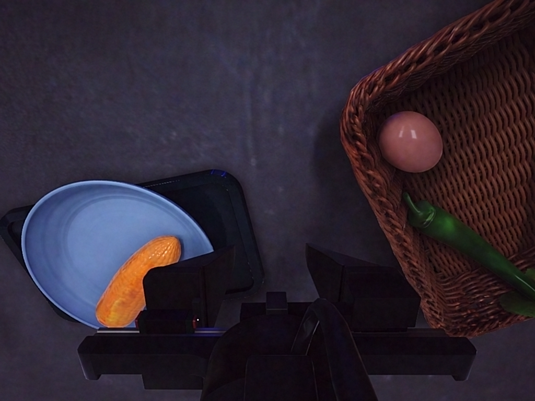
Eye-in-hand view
sideways offset of the pinkish brown egg from fingertips: right by 10.9 cm
the long green vegetable at (x=441, y=221) left or right of hand: right
hand-frame displacement to pixel (x=224, y=198): left by 4.7 cm, up by 1.4 cm, forward by 7.8 cm
